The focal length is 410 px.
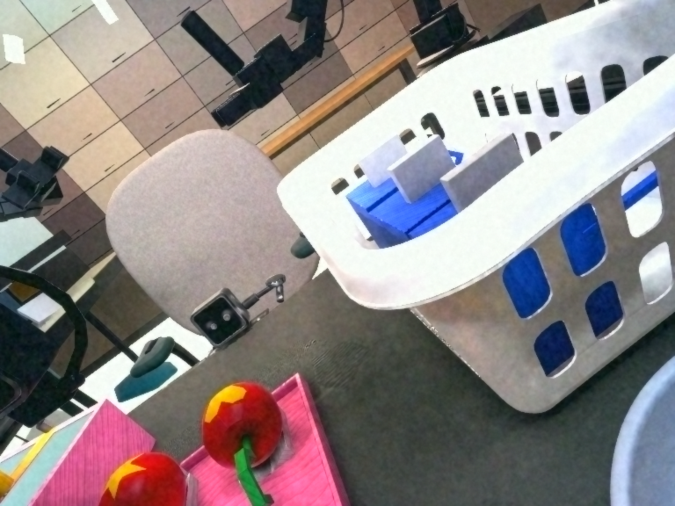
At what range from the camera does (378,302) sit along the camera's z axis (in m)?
0.13

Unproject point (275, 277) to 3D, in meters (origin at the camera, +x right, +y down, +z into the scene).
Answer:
(-0.070, 0.027, 0.456)

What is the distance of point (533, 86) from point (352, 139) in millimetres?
145

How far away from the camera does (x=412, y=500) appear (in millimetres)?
182

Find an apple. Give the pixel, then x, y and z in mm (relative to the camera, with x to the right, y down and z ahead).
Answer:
(237,442), at (-56, 107, 229)

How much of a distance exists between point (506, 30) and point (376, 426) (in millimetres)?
610

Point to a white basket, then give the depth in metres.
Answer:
(642, 268), 0.203 metres

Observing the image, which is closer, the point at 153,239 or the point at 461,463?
the point at 461,463

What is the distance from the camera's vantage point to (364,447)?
8.71 inches

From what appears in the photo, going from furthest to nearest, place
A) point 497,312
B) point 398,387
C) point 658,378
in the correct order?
point 398,387 → point 497,312 → point 658,378

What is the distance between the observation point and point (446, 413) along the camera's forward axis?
0.21m

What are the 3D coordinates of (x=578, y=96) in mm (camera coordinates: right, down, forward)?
(233, -151, 392)

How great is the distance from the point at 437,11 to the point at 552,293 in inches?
22.45

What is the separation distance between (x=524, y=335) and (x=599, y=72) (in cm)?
16.9

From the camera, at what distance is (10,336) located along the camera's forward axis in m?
0.16

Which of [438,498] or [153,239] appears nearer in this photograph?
[438,498]

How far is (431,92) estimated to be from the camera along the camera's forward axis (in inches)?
14.21

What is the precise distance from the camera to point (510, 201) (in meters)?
0.11

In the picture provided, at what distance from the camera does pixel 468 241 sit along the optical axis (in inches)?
4.31
